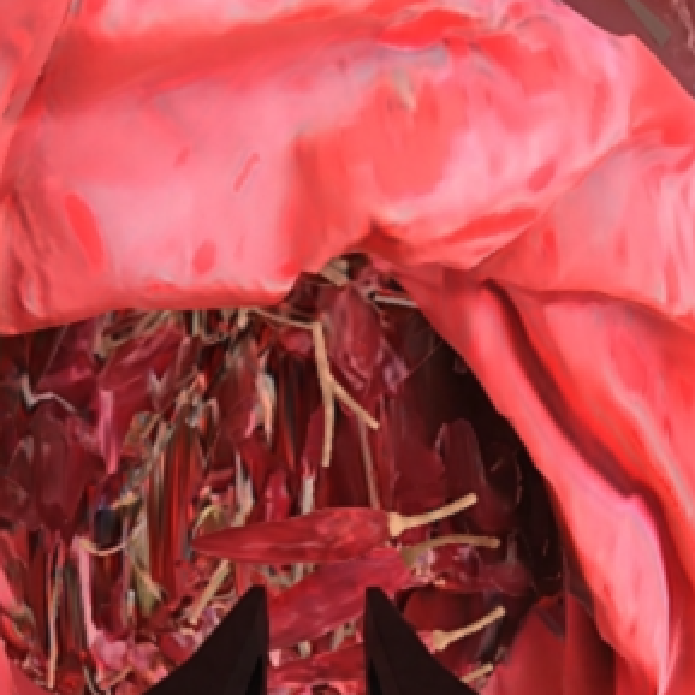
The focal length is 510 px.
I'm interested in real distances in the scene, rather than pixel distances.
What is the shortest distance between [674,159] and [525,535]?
0.597ft

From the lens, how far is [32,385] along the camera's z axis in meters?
0.15

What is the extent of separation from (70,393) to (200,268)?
99 mm

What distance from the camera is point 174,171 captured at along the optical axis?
0.14m

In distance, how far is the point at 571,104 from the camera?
0.12 metres

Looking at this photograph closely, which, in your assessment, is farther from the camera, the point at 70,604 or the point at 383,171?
the point at 70,604

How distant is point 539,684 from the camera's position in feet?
0.69

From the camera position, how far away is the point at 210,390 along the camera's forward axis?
0.22 meters

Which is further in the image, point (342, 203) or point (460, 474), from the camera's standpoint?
point (460, 474)

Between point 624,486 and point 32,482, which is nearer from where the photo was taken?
point 624,486

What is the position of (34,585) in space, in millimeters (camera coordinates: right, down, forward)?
(-169, 122, 217)

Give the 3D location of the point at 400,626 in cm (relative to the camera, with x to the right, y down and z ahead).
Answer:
(0.9, 4.7, 7.7)

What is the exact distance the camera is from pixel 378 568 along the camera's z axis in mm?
200

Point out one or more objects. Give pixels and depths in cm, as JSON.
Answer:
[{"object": "forked tan stalk", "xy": [342, 395], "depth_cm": 20.2}, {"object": "red chili", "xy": [258, 544], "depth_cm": 19.2}]

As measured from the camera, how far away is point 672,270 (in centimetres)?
14.5

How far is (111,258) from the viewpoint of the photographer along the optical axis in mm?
141

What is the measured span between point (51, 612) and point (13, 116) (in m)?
0.25

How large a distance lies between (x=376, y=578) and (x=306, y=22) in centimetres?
20.1
